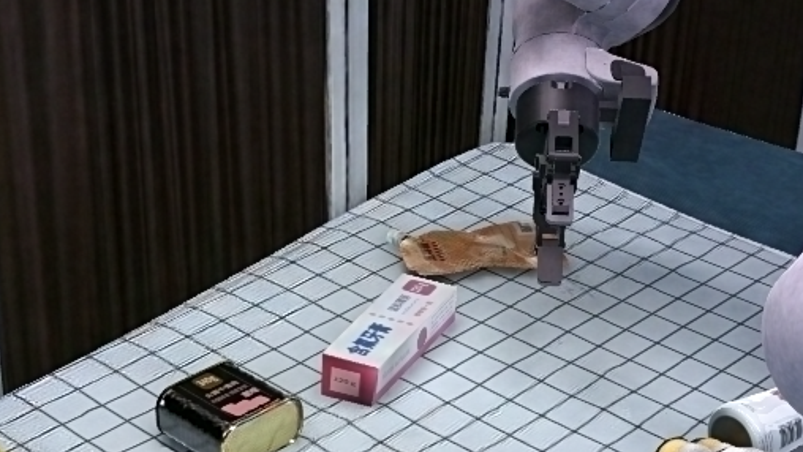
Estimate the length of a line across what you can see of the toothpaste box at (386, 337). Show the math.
Physical size ≈ 6.8 cm
Opposite edges: (362, 313), (412, 364)
Size in pixels = √((412 - 362)² + (364 - 313)²) = 71 px
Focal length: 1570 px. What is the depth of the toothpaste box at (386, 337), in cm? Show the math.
Distance = focal length · physical size / size in pixels = 1570 · 6.8 / 71 = 150.4 cm
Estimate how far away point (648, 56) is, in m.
2.355
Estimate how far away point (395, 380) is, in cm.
146.4
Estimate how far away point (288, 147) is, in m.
1.731
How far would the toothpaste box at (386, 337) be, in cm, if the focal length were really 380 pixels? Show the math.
Distance = focal length · physical size / size in pixels = 380 · 6.8 / 71 = 36.4 cm
